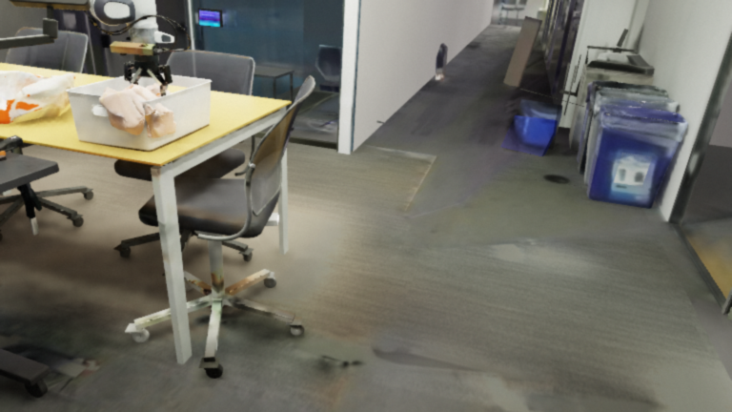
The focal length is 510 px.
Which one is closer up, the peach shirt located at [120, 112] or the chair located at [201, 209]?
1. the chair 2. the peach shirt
2
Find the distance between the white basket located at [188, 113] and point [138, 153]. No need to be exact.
0.2 m
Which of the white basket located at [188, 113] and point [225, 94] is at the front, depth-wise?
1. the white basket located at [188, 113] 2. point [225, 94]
1
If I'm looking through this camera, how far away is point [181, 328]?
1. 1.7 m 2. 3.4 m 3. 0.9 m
1
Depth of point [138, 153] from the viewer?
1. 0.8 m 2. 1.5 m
2
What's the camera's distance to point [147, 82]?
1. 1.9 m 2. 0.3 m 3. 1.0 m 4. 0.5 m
1
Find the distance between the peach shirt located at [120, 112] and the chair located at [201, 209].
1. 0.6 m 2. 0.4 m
2
